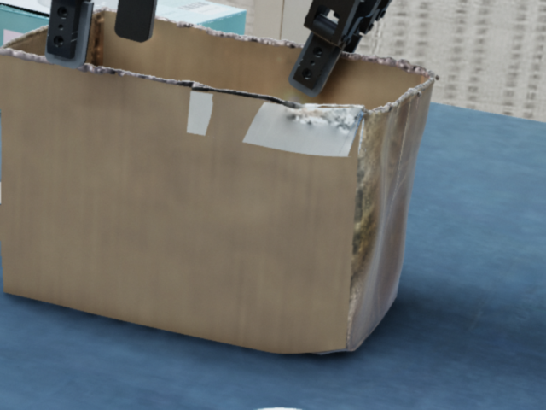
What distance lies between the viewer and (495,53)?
6.008ft

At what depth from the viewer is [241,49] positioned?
990 millimetres

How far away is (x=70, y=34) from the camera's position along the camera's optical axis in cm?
82.1

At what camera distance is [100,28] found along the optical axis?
101.4 cm

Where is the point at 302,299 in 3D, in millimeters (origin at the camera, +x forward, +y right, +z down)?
(885, 17, 54)

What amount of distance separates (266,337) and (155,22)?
0.234 metres

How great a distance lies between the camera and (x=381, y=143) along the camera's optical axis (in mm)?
856

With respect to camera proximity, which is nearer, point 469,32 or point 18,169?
point 18,169

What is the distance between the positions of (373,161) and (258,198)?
6.9 cm

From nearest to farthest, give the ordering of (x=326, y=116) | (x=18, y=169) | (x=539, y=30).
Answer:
1. (x=326, y=116)
2. (x=18, y=169)
3. (x=539, y=30)

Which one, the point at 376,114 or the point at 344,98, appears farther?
the point at 344,98

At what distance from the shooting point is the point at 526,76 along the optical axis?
72.20 inches

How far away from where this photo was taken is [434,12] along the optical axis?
1.827 meters

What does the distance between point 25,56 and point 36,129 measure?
0.044m

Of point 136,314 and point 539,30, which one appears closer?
point 136,314

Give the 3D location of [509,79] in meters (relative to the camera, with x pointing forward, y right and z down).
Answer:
(1.838, 0.284, -0.150)

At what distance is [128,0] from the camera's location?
0.909m

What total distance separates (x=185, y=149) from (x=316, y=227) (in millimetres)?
87

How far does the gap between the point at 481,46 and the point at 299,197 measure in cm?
101.3

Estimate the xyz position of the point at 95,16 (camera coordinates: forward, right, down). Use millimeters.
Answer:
(1010, -117, -124)

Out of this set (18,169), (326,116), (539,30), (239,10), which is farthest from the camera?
(539,30)

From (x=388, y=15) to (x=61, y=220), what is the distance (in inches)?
38.77

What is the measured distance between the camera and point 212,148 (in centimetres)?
86.8
